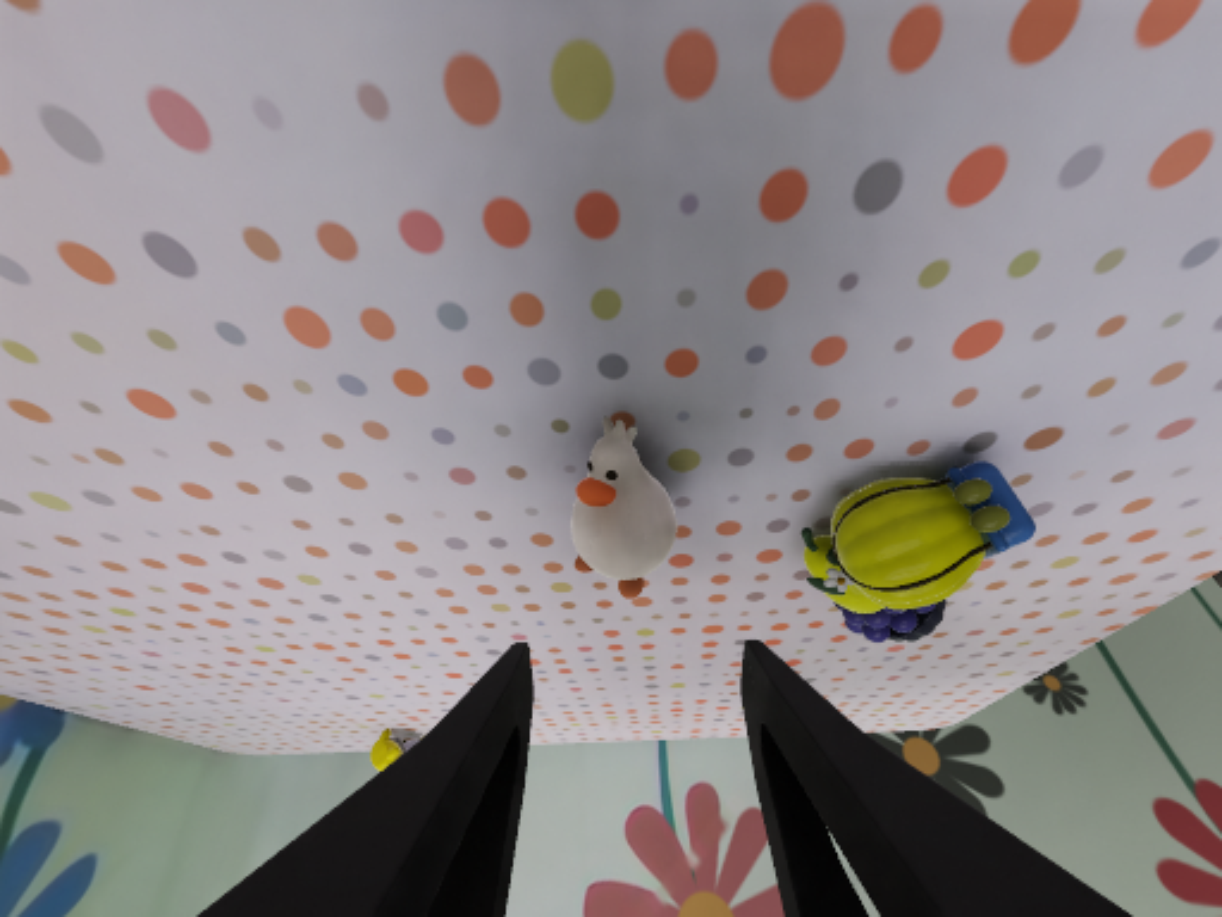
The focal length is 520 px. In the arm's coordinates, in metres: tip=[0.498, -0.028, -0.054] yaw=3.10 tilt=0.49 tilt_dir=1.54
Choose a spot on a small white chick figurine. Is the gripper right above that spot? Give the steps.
Small white chick figurine: at (643, 528)
Spot straight below the gripper: (631, 535)
Offset right in the image ~ 0.003 m
Offset up in the image ~ 0.000 m
Image right, in the arm's axes = (cos(yaw), sin(yaw)) = (cos(3.10), sin(3.10)) = (-0.999, 0.042)
Image up, in the arm's axes = (-sin(yaw), cos(yaw)) = (-0.042, -0.999)
Move = offset right * image right + offset up * image up = 0.003 * (-0.999, 0.042) + 0.000 * (-0.042, -0.999) = (-0.003, 0.000) m
New position = tip + move = (0.498, -0.028) + (-0.003, 0.000) = (0.495, -0.028) m
Length of the move = sqrt((-0.003)**2 + 0.000**2) = 0.003 m
Lined up (within 0.02 m)? 0.003 < 0.02, so yes
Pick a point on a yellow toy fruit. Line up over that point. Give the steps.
Yellow toy fruit: at (924, 528)
Spot straight below the gripper: (631, 535)
Offset right in the image ~ 0.071 m
Offset up in the image ~ -0.004 m
Image right, in the arm's axes = (cos(yaw), sin(yaw)) = (cos(3.10), sin(3.10)) = (-0.999, 0.042)
Image up, in the arm's axes = (-sin(yaw), cos(yaw)) = (-0.042, -0.999)
Move = offset right * image right + offset up * image up = 0.071 * (-0.999, 0.042) + (-0.004) * (-0.042, -0.999) = (-0.071, 0.007) m
New position = tip + move = (0.498, -0.028) + (-0.071, 0.007) = (0.427, -0.021) m
Length of the move = sqrt((-0.071)**2 + 0.007**2) = 0.071 m
Lined up already (within 0.02 m)? 0.071 >= 0.02, so no
